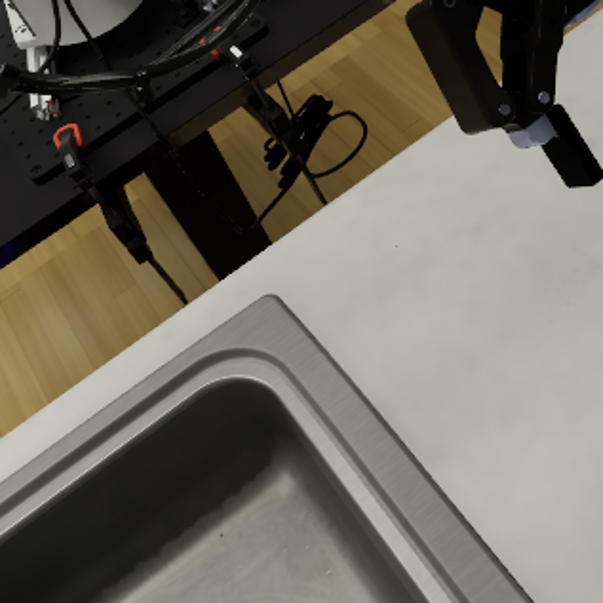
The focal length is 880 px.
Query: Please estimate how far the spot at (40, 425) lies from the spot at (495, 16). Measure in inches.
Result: Just about 67.3 in.
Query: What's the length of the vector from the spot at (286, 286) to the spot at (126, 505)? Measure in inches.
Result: 9.0 in or so.
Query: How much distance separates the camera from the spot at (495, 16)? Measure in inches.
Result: About 82.1 in from the camera.
